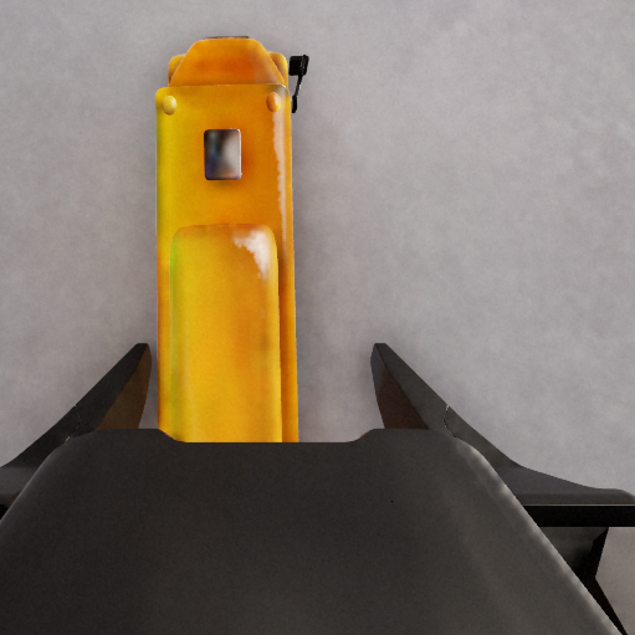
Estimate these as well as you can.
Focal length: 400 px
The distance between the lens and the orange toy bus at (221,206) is 12 centimetres.
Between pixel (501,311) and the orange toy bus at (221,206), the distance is 13 centimetres.
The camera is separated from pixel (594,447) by 20 centimetres.
